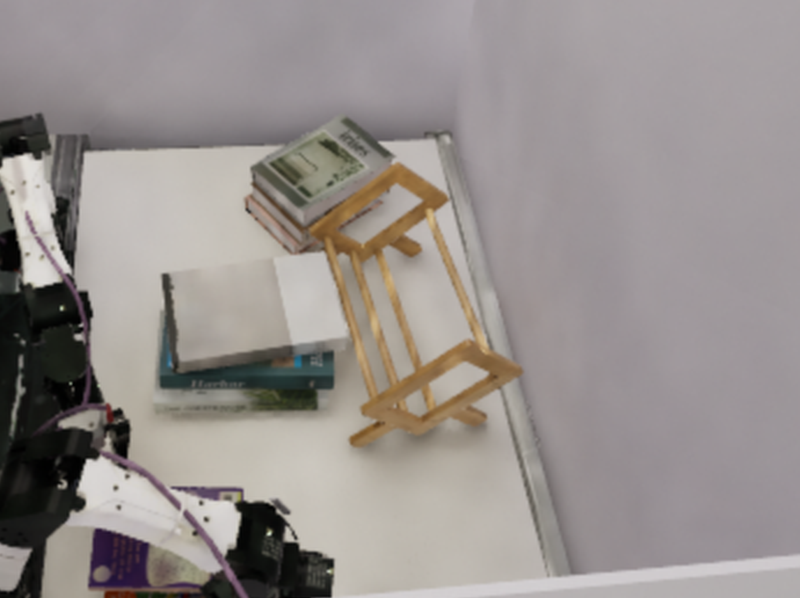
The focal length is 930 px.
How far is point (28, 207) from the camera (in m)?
1.232
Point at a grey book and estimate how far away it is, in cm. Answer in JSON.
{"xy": [330, 161], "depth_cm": 166.6}
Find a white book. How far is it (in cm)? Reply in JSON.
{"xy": [260, 397], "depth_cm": 142.6}
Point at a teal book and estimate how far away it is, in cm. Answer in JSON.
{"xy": [300, 367], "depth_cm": 141.9}
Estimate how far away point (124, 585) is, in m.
1.185
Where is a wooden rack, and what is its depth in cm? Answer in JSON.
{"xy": [462, 409], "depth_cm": 138.9}
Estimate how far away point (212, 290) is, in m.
1.472
